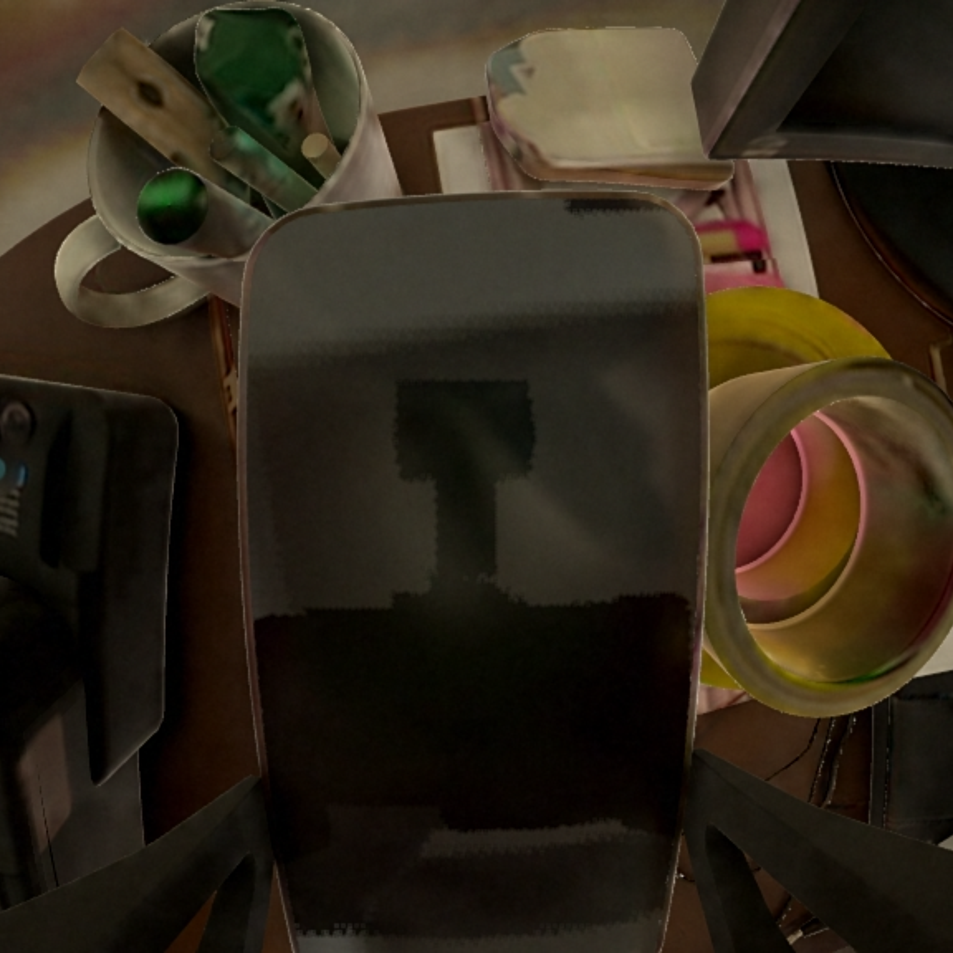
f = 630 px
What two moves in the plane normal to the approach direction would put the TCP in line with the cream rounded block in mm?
right: 70 millimeters, up: 165 millimeters
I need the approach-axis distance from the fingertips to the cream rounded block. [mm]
153 millimeters
